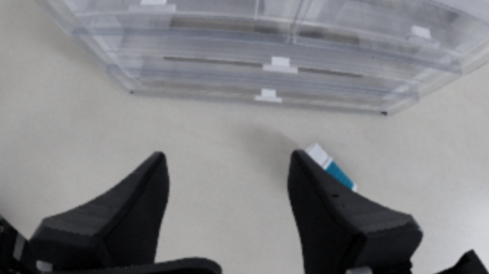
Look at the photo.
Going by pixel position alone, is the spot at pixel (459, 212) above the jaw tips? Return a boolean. false
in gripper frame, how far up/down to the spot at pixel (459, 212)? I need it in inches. down: 7.0 in
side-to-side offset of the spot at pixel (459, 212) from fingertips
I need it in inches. right: 13.4 in
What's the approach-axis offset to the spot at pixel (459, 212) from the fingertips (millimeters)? 84 mm
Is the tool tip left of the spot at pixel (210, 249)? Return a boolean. false
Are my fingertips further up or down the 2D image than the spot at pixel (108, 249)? up
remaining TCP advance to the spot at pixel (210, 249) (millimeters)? 81 mm
